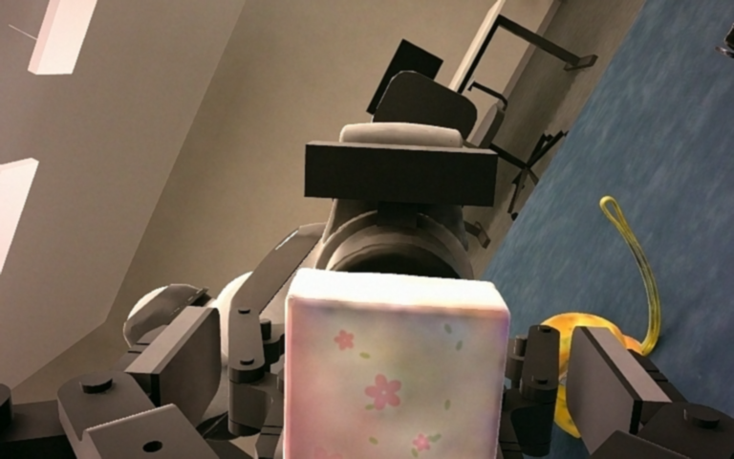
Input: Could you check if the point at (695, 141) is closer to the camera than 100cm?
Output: yes
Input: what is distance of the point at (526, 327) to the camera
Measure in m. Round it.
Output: around 0.61m
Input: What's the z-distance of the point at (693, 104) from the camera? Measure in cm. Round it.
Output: around 50cm
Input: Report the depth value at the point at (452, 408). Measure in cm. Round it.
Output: around 14cm
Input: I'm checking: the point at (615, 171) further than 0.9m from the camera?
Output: no
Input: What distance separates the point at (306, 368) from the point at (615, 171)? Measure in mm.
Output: around 530mm
